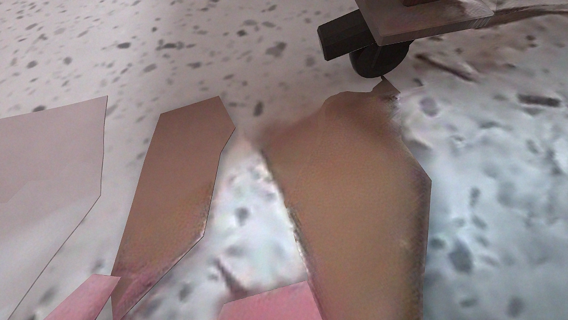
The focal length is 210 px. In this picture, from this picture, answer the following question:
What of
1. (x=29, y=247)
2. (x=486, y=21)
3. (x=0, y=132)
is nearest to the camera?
(x=486, y=21)

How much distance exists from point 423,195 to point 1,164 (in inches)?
13.36

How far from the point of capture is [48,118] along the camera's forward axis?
203mm

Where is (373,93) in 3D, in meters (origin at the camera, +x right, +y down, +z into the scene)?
(0.083, -0.063, 0.197)

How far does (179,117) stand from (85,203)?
101 mm

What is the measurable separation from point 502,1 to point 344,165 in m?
0.269

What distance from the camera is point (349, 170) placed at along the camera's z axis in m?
0.162

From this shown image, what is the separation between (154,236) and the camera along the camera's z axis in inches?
5.91

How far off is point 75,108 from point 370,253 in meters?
0.292

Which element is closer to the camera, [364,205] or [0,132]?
[364,205]

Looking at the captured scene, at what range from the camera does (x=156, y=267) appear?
140 millimetres

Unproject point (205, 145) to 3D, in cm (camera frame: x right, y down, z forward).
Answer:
(-6.8, -1.3, 18.1)

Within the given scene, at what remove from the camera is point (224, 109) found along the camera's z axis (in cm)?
19.6

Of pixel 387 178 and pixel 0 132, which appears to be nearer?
pixel 387 178

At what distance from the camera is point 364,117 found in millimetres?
185

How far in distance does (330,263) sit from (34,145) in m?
0.275

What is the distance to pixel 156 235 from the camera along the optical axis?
0.151 m

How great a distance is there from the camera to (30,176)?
0.180 m

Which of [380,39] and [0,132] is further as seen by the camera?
[0,132]

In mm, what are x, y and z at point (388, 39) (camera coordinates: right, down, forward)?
(68, -78, 137)

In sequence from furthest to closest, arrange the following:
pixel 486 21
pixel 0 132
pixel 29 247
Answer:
pixel 0 132
pixel 29 247
pixel 486 21

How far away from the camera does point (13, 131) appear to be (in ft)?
0.640
